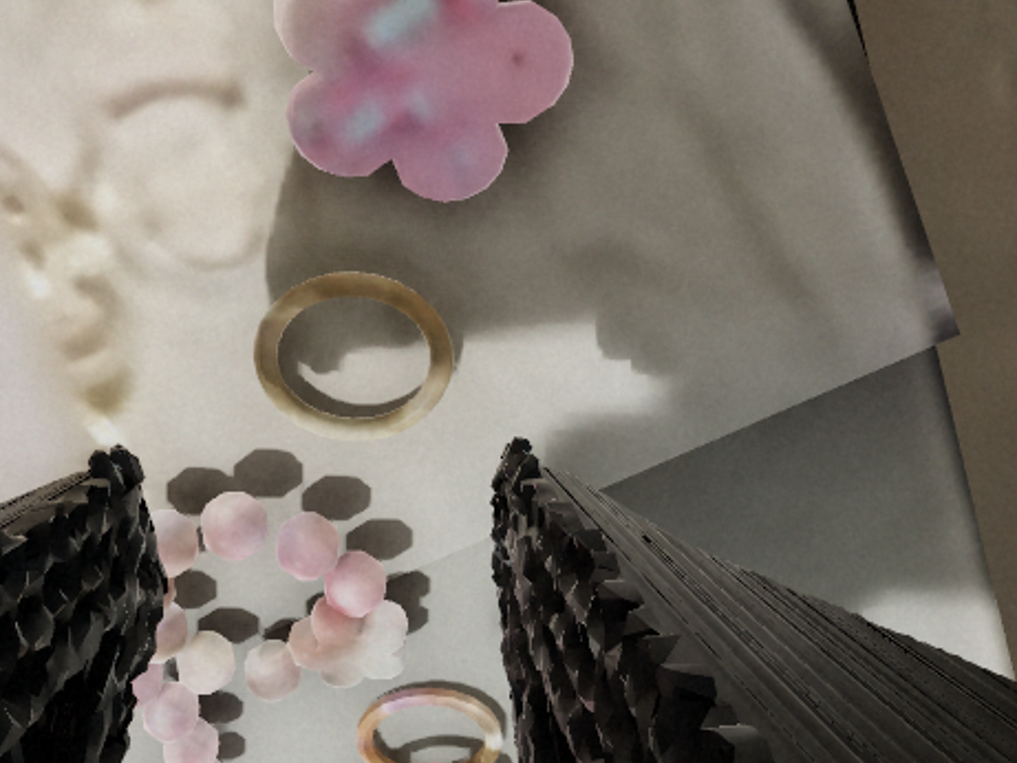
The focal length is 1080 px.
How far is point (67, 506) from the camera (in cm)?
8.0
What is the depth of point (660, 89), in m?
0.108
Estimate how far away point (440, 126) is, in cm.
10.2
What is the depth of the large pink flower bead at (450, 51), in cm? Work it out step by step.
Actual size ≈ 2.7 cm
Opposite edges: (284, 116), (550, 13)
Size in the image = √((550 − 284)² + (116 − 13)²) = 285 px
Distance from the camera = focal length × actual size / size in the image = 1080 × 2.7 / 285 = 10.2 cm
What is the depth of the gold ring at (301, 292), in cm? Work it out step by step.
Actual size ≈ 2.3 cm
Opposite edges: (254, 356), (453, 356)
Size in the image = 453 − 254 = 199 px
Distance from the camera = focal length × actual size / size in the image = 1080 × 2.3 / 199 = 12.5 cm
